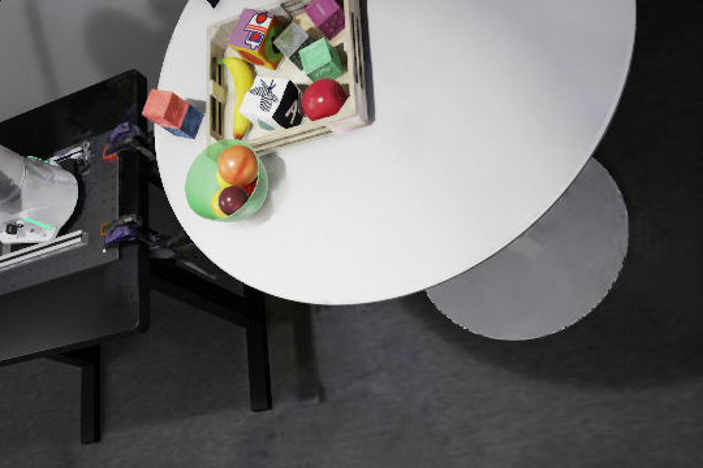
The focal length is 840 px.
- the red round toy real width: 8 centimeters
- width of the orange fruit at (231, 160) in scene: 7 centimeters
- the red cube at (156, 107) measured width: 8 centimeters
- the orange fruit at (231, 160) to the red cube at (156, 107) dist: 23 centimeters
